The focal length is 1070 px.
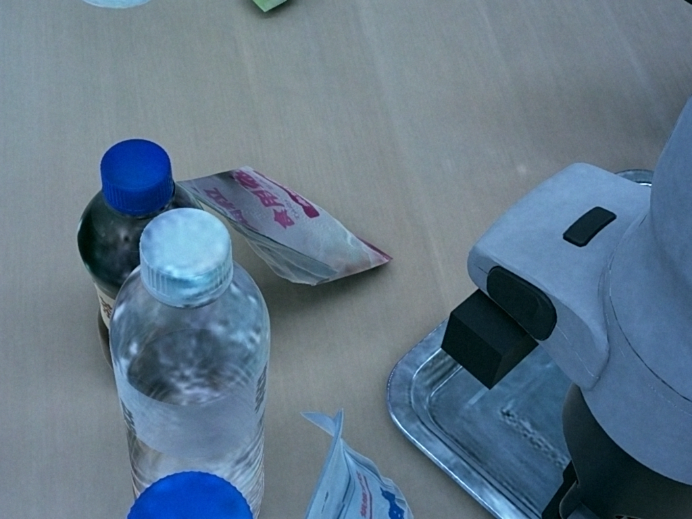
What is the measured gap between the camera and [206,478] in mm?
322

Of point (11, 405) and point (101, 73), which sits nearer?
point (11, 405)

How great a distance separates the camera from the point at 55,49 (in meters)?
0.713

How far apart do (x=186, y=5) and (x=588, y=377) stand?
0.492 m

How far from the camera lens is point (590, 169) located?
400 mm

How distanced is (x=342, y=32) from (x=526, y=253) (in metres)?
0.415

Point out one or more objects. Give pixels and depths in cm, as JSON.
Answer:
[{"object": "white sugar bag", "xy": [372, 493], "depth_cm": 41.4}]

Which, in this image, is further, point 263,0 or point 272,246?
point 263,0

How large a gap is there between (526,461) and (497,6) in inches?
14.38

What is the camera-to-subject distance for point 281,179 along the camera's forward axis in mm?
665

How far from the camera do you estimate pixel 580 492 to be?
0.408 m

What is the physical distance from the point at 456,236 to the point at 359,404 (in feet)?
0.435

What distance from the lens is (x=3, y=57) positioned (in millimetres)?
704

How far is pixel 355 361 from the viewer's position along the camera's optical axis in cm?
59.2

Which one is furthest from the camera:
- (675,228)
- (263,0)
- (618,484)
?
(263,0)

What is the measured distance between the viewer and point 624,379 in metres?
0.339

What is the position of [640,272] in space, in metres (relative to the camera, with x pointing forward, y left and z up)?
(0.323, -0.089, -0.004)

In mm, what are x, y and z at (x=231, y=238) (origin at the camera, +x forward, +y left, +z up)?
(634, 68, 13)
